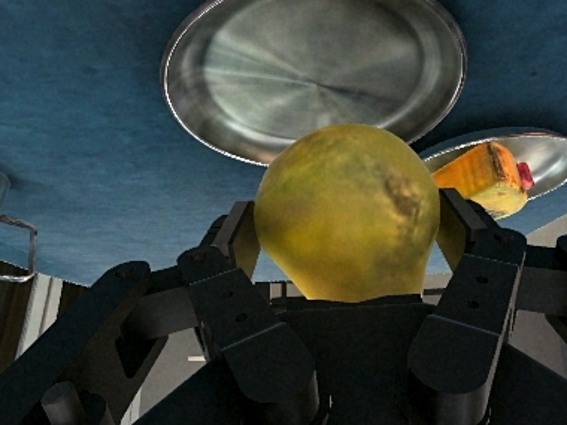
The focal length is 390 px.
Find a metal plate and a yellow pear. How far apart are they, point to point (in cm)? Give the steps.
Metal plate: pixel (251, 38), depth ≈ 16.0 cm
Yellow pear: pixel (326, 216), depth ≈ 12.5 cm
Difference in the image plane ≈ 7.8 cm
Depth difference = 16.0 − 12.5 = 3.5 cm
Total distance = √(difference in the image plane² + depth difference²) = √(7.8² + 3.5²) = 8.5 cm
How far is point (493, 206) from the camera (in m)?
0.271
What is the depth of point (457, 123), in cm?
23.4
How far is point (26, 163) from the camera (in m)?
0.242
